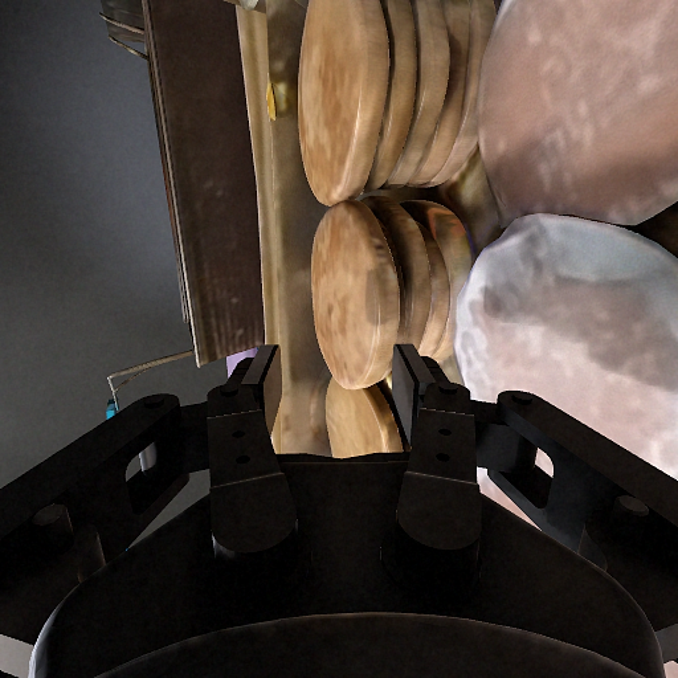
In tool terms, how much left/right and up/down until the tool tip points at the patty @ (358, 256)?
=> Centering the claw on the patty @ (358, 256) means moving it 11 mm right and 36 mm up.
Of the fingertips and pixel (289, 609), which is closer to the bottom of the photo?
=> Pixel (289, 609) is nearer the bottom of the photo than the fingertips.
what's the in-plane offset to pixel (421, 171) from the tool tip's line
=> The lateral and vertical move bringing the gripper in line with pixel (421, 171) is 43 mm right and 74 mm up.
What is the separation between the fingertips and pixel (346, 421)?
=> The straight-line distance between the gripper tips and pixel (346, 421) is 139 mm.
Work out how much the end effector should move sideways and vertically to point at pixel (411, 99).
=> The lateral and vertical move bringing the gripper in line with pixel (411, 99) is 33 mm right and 101 mm up.
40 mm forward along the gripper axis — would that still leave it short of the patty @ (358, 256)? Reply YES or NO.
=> YES
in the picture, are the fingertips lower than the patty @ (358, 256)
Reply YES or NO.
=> YES.
